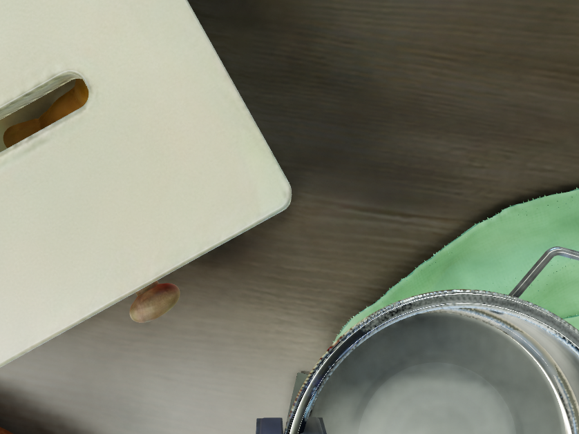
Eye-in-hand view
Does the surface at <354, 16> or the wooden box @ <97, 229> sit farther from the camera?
The surface at <354, 16>, it's more distant.
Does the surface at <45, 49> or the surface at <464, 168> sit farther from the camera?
The surface at <464, 168>, it's more distant.
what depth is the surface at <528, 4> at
It's roughly 334 millimeters from the lens.
